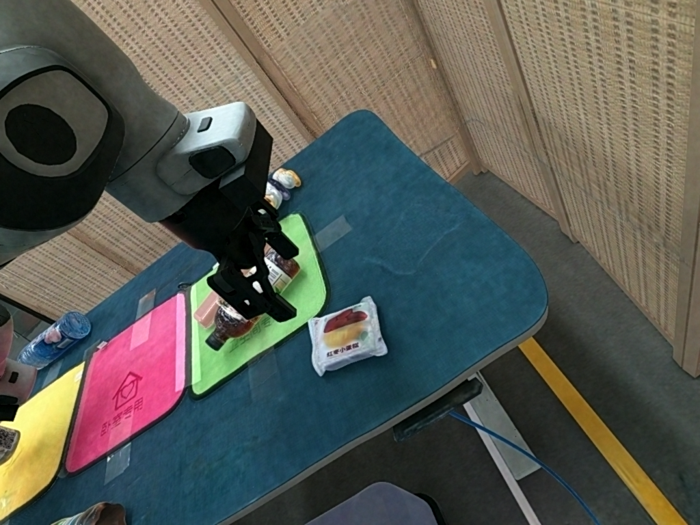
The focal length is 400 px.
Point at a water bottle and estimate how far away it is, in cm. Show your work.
Location: (40, 356)
Edge pixels: (44, 330), (62, 353)
Size in the image = √((62 - 44)² + (353 - 330)²) = 29 px
Real size ≈ 6.7 cm
Distance from the camera = focal length · real size / size in the image = 400 · 6.7 / 29 = 92.4 cm
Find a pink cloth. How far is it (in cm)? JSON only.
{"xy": [135, 400], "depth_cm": 72.1}
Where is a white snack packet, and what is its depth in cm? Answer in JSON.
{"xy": [359, 325], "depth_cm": 53.1}
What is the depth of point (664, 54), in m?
0.491
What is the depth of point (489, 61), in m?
1.021
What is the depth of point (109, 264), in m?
1.590
